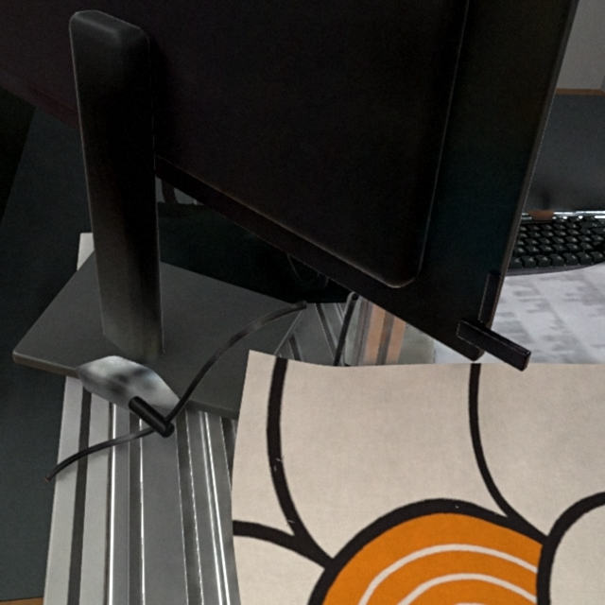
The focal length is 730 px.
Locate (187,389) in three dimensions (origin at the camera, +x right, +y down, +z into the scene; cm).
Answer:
(-9.2, 7.0, 58.2)

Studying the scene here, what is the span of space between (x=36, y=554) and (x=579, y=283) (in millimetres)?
1071

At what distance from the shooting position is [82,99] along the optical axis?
1.836 feet

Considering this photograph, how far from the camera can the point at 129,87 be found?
521 millimetres

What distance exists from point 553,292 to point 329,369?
38.6cm

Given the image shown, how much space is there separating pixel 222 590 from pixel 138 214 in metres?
0.293

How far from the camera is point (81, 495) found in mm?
584

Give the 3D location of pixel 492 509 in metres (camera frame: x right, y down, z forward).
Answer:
(0.152, 0.165, 0.584)

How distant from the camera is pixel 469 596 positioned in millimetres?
524

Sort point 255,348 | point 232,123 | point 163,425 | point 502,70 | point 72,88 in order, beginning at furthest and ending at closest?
point 255,348
point 72,88
point 163,425
point 232,123
point 502,70

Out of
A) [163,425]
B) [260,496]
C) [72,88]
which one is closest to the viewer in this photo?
[260,496]

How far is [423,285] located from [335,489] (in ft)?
0.610

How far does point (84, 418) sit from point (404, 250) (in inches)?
13.97

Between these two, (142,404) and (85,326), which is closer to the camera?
(142,404)

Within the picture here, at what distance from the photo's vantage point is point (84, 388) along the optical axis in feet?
2.241

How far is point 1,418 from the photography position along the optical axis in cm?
161.5

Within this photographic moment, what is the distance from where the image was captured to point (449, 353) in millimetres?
736

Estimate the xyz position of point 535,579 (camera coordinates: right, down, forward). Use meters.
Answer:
(0.172, 0.205, 0.540)

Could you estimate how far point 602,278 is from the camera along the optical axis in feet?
2.848

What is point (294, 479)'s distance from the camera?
1.849ft

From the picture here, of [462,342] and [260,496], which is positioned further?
[260,496]

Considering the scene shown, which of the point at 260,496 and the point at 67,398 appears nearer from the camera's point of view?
the point at 260,496

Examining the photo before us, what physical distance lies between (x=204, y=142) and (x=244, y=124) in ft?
0.171
